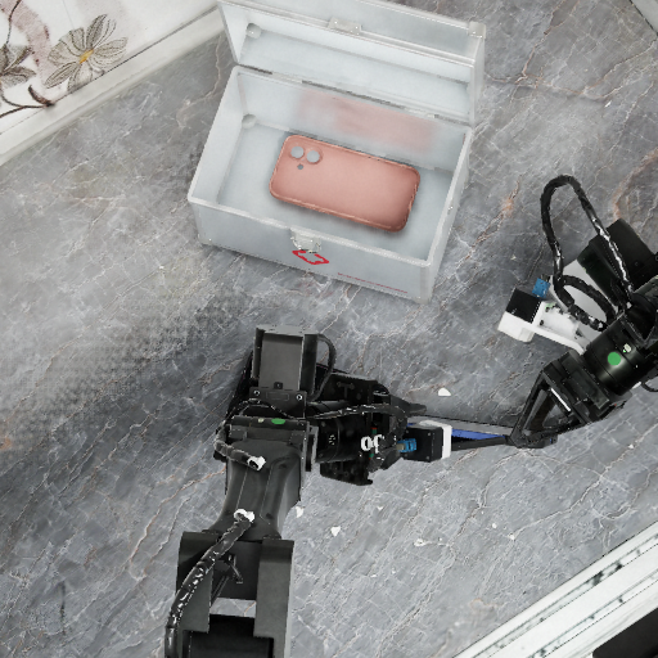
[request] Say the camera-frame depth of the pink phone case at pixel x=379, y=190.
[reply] approx. 2.1 m
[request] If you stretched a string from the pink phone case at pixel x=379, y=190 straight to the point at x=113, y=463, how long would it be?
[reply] approx. 0.4 m
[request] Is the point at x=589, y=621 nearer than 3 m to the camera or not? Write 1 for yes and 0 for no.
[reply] 1
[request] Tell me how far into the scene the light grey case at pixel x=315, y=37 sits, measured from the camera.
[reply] approx. 2.0 m
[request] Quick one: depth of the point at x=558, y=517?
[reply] approx. 2.0 m
